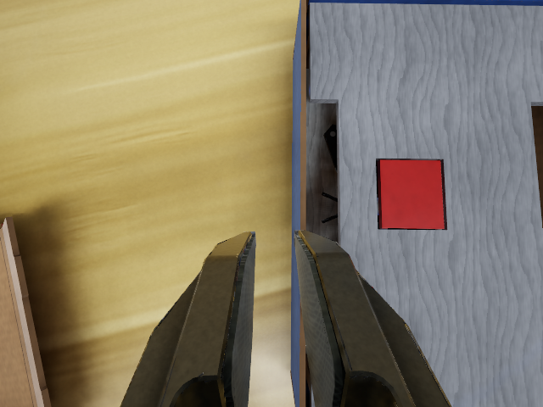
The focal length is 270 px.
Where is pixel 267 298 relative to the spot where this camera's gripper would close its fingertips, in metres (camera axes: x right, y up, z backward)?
(-0.004, -0.051, -0.089)

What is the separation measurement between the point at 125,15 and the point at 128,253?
171 millimetres

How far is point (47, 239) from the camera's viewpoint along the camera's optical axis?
0.18m

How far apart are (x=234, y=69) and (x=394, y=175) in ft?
0.45

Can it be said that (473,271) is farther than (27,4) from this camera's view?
No

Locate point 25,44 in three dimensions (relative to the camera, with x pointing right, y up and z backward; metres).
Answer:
(-0.176, 0.114, -0.196)

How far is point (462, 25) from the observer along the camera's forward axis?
0.13m

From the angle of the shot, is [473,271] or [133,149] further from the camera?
[133,149]

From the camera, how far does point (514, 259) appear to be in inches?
4.82

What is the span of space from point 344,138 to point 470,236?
7.2 cm

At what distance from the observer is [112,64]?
0.19 metres

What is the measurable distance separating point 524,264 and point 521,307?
0.062 feet

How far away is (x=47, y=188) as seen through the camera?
185 mm

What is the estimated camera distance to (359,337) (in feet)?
0.13

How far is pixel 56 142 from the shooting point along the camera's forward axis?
0.19 meters

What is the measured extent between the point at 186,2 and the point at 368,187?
0.626ft

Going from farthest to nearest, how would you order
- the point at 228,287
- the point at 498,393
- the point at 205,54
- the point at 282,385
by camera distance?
the point at 205,54 → the point at 282,385 → the point at 498,393 → the point at 228,287

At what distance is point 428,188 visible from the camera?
0.13 m

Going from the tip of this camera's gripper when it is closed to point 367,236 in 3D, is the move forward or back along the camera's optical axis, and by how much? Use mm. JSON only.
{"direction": "forward", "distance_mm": 35}

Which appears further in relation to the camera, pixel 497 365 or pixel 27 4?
pixel 27 4

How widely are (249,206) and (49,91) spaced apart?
16.3cm

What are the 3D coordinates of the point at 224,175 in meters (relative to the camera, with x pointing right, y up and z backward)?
(-0.032, 0.019, -0.186)

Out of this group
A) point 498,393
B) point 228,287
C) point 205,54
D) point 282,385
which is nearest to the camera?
point 228,287

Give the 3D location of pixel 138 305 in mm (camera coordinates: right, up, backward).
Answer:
(-86, -66, -177)

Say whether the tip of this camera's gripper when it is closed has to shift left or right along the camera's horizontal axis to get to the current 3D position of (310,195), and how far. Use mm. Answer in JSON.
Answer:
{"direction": "right", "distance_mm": 23}

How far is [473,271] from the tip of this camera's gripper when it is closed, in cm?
9.7

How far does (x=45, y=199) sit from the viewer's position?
184 mm
